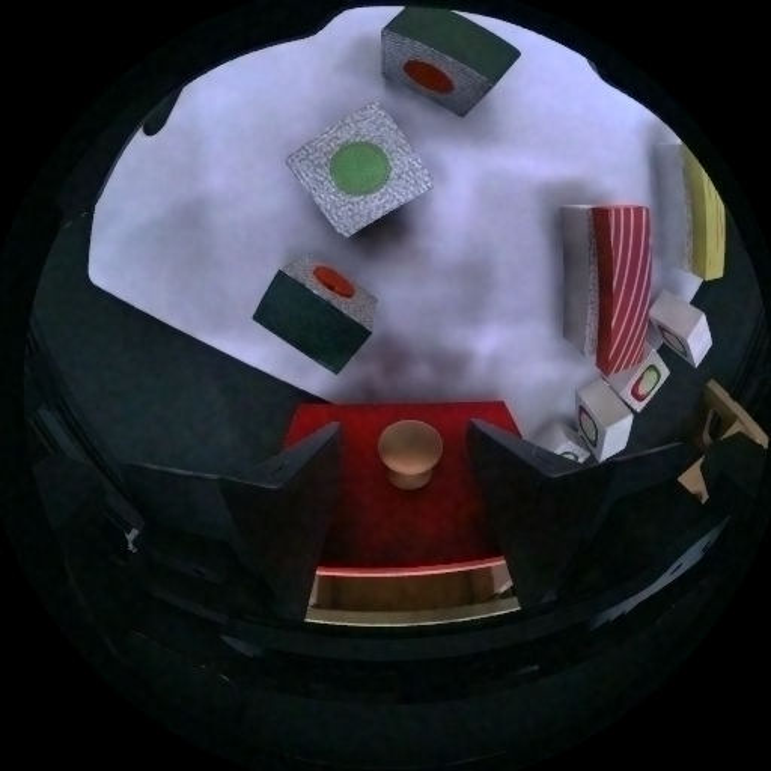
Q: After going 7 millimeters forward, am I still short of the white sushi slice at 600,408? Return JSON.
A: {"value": true}
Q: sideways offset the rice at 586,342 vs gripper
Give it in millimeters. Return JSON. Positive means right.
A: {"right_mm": 86}
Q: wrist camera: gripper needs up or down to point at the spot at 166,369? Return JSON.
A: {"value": "up"}
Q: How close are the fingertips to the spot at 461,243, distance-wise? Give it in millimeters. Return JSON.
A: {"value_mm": 83}
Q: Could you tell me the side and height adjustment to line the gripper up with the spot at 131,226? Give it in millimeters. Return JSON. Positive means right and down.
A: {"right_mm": -142, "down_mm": -105}
